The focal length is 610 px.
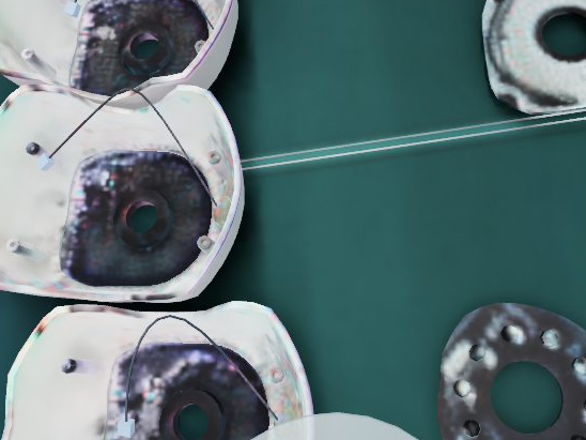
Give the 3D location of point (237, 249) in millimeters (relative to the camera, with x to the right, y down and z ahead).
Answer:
(-19, 10, 216)

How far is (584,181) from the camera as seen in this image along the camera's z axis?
20.2 cm

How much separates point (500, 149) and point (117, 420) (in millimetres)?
158

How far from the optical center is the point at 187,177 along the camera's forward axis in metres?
0.223

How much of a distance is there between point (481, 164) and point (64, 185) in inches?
5.88

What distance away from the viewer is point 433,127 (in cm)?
21.6

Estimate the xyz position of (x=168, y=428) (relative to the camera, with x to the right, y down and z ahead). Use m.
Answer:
(-0.039, 0.066, 0.198)

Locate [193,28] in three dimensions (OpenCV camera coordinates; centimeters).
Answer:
(-3.8, -7.4, 24.1)

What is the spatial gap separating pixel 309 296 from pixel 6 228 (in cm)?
10.3

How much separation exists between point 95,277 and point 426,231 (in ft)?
0.379

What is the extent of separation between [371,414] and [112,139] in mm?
132

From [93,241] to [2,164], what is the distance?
1.53 inches

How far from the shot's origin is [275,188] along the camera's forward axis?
22.0cm

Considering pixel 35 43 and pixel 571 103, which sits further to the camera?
pixel 35 43

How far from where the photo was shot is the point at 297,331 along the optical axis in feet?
0.672

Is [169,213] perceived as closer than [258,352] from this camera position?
No

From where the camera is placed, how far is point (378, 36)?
23.0 centimetres

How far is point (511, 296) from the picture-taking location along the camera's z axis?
19.6 centimetres

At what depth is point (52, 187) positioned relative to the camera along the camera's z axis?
225mm

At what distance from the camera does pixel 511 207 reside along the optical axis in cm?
20.4

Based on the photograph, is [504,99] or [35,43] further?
[35,43]
